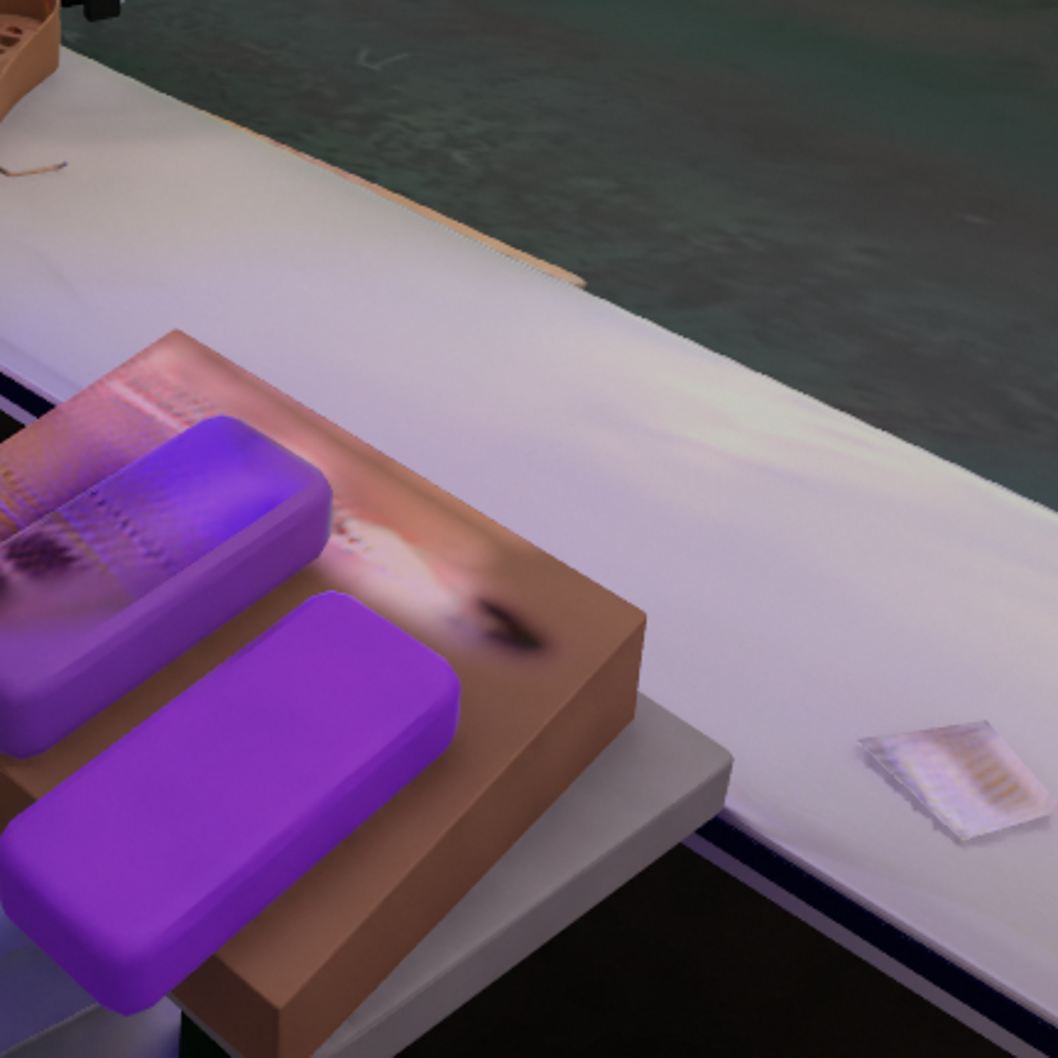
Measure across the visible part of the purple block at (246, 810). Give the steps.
Physical size ≈ 5.2 cm
Edge pixels: (158, 710), (303, 876)
Apparent size = √((303 - 158)² + (876 - 710)²) = 220 px
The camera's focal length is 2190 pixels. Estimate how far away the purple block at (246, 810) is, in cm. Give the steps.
Depth = focal length × physical size / apparent size = 2190 × 5.2 / 220 = 51.8 cm
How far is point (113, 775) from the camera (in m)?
0.493
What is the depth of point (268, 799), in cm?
48.7
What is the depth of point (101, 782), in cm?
49.1
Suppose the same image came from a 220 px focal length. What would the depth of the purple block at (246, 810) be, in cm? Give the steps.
Depth = focal length × physical size / apparent size = 220 × 5.2 / 220 = 5.2 cm
